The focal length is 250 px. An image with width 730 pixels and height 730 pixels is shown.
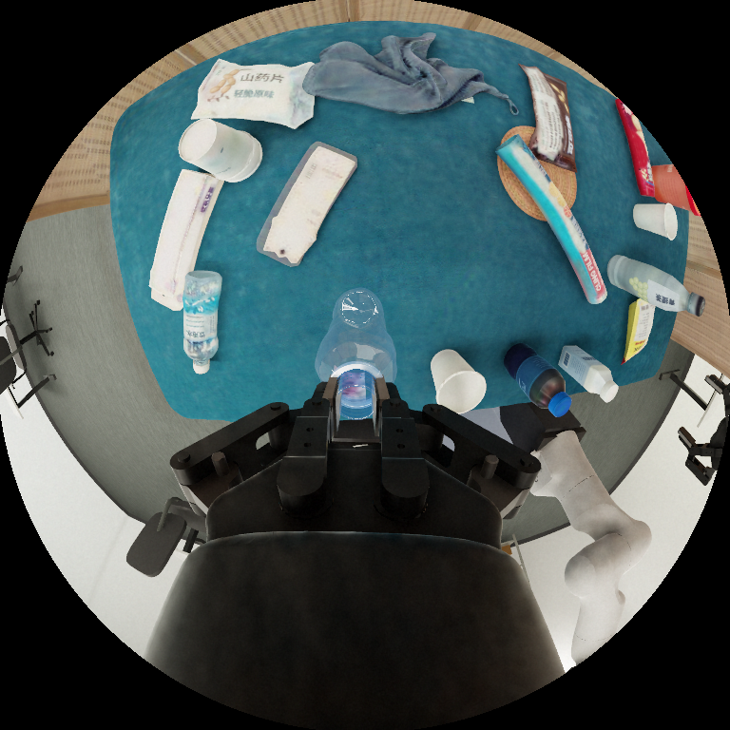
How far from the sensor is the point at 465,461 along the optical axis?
8.9 centimetres

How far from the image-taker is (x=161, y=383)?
42.5 centimetres

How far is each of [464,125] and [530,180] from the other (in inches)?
4.59

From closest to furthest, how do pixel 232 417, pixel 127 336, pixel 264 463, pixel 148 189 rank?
pixel 264 463
pixel 148 189
pixel 232 417
pixel 127 336

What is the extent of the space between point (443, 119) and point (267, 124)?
23.7 centimetres

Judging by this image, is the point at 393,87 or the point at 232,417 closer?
the point at 393,87

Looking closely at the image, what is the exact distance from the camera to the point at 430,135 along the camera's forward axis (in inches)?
9.00

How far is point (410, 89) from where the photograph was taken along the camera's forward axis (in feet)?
0.58

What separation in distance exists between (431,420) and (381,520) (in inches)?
2.24

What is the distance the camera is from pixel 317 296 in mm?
345

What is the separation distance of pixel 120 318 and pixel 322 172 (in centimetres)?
178.4

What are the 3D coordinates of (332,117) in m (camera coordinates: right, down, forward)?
(-0.043, -0.324, 0.217)

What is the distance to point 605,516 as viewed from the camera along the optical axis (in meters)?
0.28

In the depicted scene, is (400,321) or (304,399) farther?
(304,399)

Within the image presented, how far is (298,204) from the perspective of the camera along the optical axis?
0.902 ft

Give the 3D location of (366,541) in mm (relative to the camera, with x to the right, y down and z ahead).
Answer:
(0, 21, 25)

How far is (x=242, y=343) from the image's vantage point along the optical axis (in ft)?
1.25
